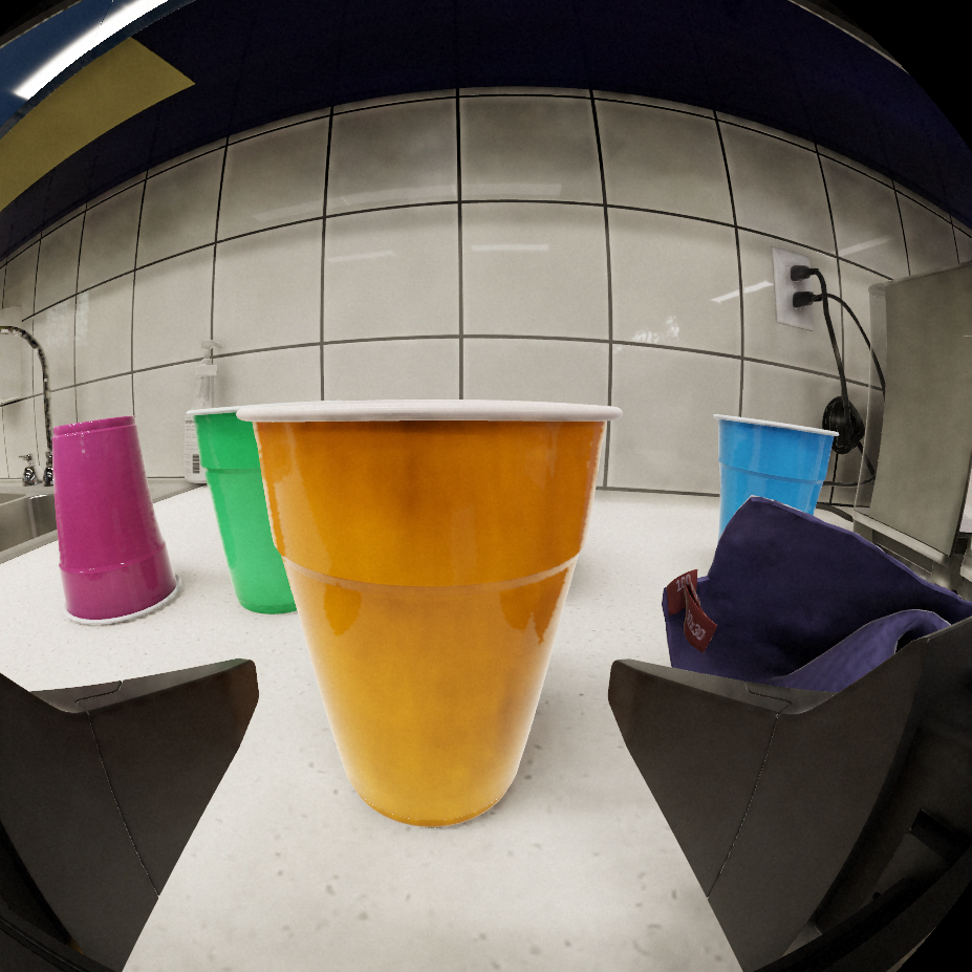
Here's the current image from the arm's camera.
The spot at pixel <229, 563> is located 18.9 cm from the end effector's fingertips.
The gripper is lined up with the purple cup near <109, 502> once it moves 19.0 cm left and 4.0 cm up.
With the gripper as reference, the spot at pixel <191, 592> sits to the left.
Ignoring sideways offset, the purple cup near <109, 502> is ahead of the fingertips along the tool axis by 12.2 cm.
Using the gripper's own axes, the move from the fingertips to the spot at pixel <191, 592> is 16.3 cm left, 2.2 cm down and 17.2 cm forward.
